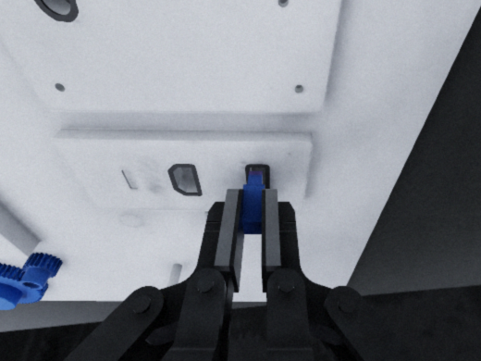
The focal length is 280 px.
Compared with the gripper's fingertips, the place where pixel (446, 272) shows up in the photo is lower.
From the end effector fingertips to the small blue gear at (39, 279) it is 19 centimeters.
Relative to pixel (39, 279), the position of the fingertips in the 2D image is higher.
